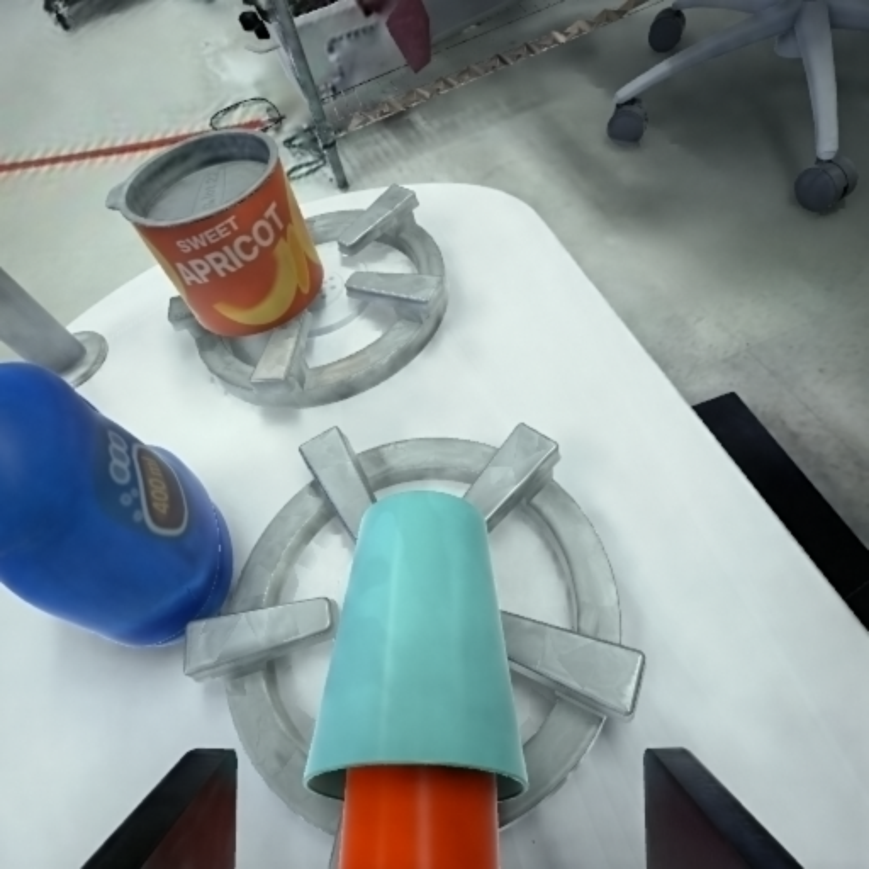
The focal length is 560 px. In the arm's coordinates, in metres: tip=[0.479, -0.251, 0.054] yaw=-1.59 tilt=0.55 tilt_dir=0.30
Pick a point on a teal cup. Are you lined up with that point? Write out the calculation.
Teal cup: pixel (408, 700)
Where the gripper would land: (459, 793)
Gap right in the picture ≈ -0.007 m
Gap up in the picture ≈ 0.016 m
Picture right, in the arm's axes = (cos(yaw), sin(yaw)) = (cos(-1.59), sin(-1.59)) = (-0.019, -1.000)
Picture up, in the arm's axes = (-sin(yaw), cos(yaw)) = (1.000, -0.019)
Move = gap right × picture right + gap up × picture up = -0.007 × (-0.019, -1.000) + 0.016 × (1.000, -0.019) = (0.016, 0.007) m
Goal = tip + move = (0.479, -0.251) + (0.016, 0.007) = (0.495, -0.244) m
Length of the move = √(0.016² + 0.007²) = 0.017 m
Lined up (within 0.02 m)? 0.017 < 0.02, so yes
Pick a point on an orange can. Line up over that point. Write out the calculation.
Orange can: pixel (235, 285)
Where the gripper would land: (459, 793)
Gap right in the picture ≈ -0.087 m
Gap up in the picture ≈ 0.174 m
Picture right, in the arm's axes = (cos(yaw), sin(yaw)) = (cos(-1.59), sin(-1.59)) = (-0.019, -1.000)
Picture up, in the arm's axes = (-sin(yaw), cos(yaw)) = (1.000, -0.019)
Move = gap right × picture right + gap up × picture up = -0.087 × (-0.019, -1.000) + 0.174 × (1.000, -0.019) = (0.176, 0.084) m
Goal = tip + move = (0.479, -0.251) + (0.176, 0.084) = (0.655, -0.167) m
Length of the move = √(0.176² + 0.084²) = 0.195 m
Already lined up (within 0.02 m)? 0.195 ≥ 0.02, so no
